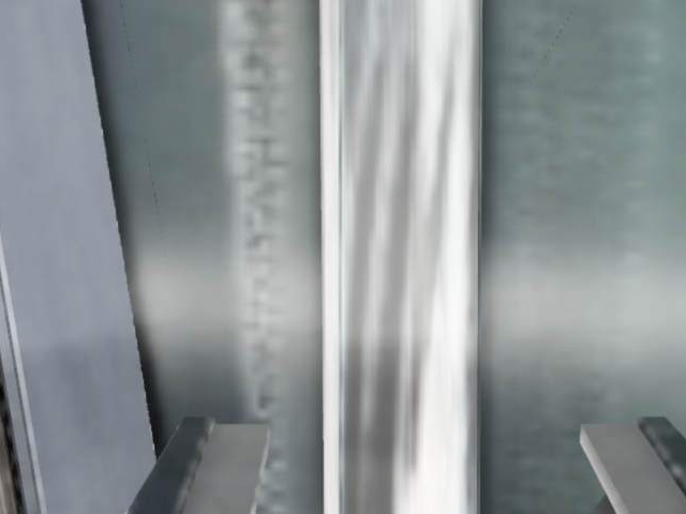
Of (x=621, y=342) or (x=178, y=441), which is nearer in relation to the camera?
(x=178, y=441)

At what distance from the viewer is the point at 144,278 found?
0.649ft

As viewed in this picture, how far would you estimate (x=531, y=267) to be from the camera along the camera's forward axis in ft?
0.65

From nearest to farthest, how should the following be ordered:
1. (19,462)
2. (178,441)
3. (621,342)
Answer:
(178,441)
(19,462)
(621,342)

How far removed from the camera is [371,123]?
7.15 inches

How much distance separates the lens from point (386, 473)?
18.4cm

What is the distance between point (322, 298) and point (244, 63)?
1.96 inches

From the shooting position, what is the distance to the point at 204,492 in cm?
11.4

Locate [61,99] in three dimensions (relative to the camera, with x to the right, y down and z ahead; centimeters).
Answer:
(-5.3, -3.0, 18.5)

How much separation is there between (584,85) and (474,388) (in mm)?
65

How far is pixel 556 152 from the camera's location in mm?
196

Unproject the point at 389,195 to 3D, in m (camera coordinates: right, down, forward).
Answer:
(0.009, -0.012, 0.182)

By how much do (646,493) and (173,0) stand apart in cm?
13.4

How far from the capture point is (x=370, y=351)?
0.18 metres

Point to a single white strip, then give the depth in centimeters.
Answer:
(409, 108), 18.1 centimeters

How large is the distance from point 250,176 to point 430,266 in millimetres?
42

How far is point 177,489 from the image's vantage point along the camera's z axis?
112mm
